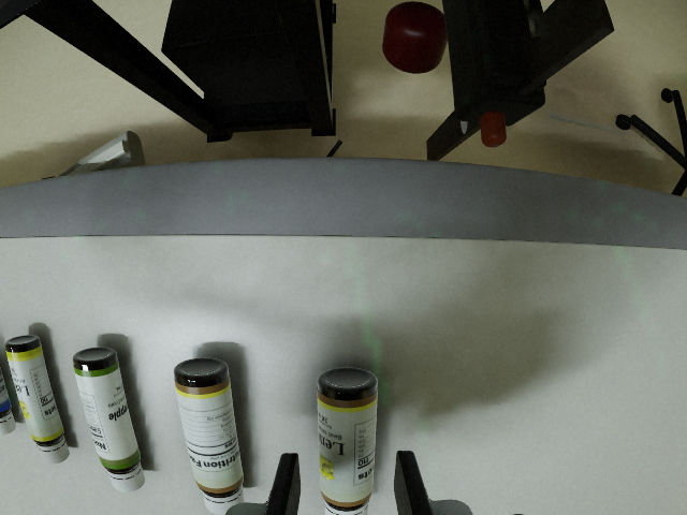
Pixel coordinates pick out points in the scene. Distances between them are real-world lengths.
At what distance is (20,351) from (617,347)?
0.319m

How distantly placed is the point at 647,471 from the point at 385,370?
0.777 feet

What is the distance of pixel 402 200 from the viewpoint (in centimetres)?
13.8

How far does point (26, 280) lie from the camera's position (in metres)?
0.138

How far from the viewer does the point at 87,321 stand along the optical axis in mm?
139

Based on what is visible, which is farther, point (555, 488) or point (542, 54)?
point (555, 488)

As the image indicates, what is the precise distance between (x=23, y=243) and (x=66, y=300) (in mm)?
50

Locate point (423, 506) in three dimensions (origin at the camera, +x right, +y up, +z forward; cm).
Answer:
(2.4, -7.4, 8.1)

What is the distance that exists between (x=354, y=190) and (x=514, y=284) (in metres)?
0.080

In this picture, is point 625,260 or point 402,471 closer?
point 402,471

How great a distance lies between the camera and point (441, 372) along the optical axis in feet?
0.455

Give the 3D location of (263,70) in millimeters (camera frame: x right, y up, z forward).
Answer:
(-133, 311, 500)

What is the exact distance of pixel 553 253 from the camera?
13.5 cm

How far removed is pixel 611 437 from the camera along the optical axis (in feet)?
0.467

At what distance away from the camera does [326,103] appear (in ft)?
1.839

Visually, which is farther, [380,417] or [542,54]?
[380,417]

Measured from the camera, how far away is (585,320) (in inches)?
5.38
